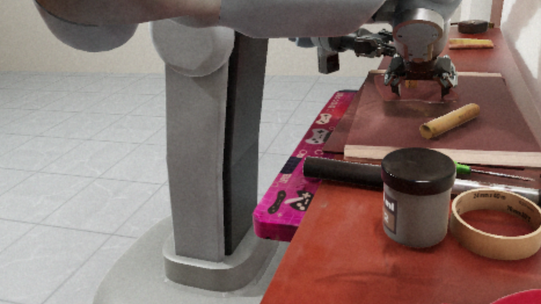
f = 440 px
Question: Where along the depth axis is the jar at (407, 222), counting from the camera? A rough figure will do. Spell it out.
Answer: Forty-three centimetres.

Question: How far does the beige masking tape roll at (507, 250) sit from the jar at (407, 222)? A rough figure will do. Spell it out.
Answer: Ten centimetres.

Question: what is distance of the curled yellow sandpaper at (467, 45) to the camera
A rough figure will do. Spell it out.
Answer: One hundred four centimetres.

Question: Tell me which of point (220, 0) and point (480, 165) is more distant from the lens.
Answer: Point (480, 165).

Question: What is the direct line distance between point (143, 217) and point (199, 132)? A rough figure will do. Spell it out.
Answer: One hundred six centimetres.

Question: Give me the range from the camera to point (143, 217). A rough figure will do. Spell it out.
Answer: One hundred seventy-eight centimetres.

